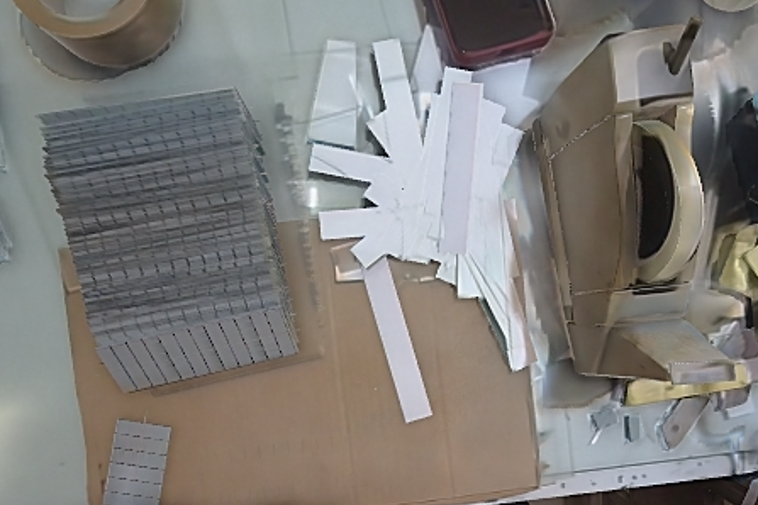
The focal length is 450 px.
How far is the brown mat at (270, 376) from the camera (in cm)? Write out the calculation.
Physical size ≈ 31.7 cm
Edge pixels: (78, 399), (501, 349)
Size in the image = sqrt((501 - 78)^2 + (399 - 349)^2) = 426 px
Depth = focal length * physical size / size in the image = 450 * 31.7 / 426 = 33.5 cm
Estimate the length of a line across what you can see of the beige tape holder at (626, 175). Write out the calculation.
Physical size ≈ 19.5 cm
Edge pixels: (614, 34), (645, 379)
Size in the image = sqrt((645 - 614)^2 + (379 - 34)^2) = 346 px
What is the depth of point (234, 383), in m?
0.333
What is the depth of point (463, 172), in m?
0.333
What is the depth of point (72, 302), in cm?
33.0
